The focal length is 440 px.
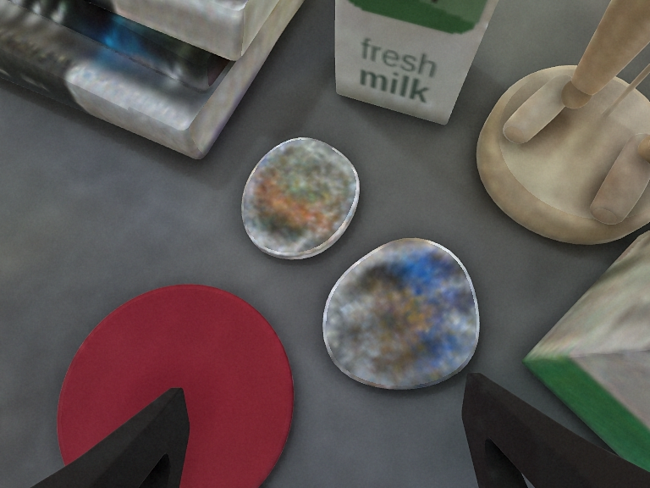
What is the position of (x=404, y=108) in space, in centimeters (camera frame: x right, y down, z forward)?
(3.5, -6.0, 19.7)

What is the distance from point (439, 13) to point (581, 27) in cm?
11.1

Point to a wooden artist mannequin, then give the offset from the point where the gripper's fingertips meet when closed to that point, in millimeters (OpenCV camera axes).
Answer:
[544, 171], offset (85, -67, 62)

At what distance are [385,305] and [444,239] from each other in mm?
39

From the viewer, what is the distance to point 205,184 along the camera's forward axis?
194 mm

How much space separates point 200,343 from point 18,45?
0.15 m

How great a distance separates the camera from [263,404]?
0.16 m

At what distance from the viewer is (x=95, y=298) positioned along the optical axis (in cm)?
18.0

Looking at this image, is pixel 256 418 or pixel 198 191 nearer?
pixel 256 418

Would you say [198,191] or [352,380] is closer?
[352,380]

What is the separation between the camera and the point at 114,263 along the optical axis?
184 mm

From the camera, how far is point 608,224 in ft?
0.54

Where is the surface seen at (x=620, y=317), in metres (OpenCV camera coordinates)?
(0.081, 0.020, 0.120)

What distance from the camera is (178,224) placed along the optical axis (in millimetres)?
189

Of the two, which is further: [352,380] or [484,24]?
[352,380]

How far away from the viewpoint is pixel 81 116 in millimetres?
208

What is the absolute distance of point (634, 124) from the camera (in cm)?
17.6

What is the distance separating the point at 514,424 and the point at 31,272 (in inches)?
7.47
